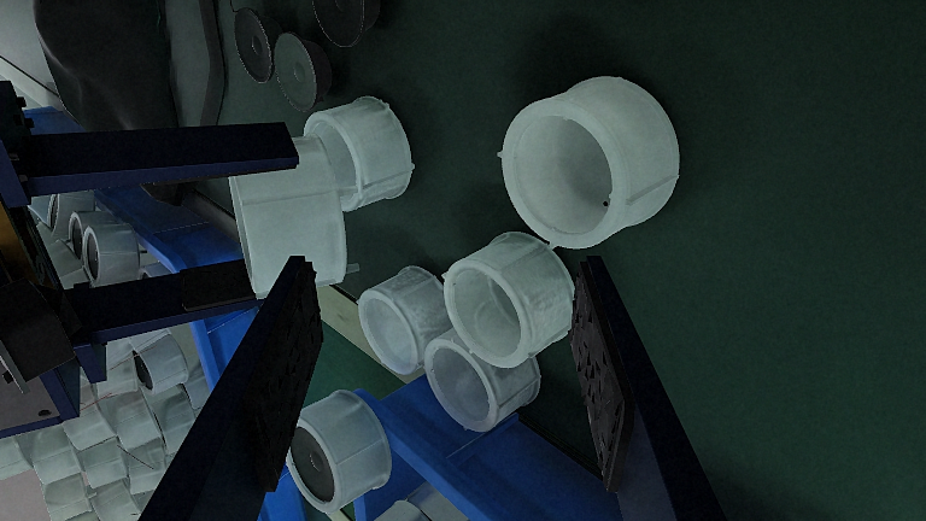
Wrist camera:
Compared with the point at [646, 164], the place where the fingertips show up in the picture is lower.
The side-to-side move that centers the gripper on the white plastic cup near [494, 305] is 2.3cm right.
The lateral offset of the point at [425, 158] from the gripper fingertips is 1.9cm left.
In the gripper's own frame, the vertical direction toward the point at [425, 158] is down.
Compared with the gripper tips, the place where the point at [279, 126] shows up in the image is higher.
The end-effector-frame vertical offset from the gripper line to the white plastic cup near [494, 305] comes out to 11.6cm down.
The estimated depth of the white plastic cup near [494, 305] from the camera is 35.6cm.
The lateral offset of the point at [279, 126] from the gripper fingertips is 7.0cm left.
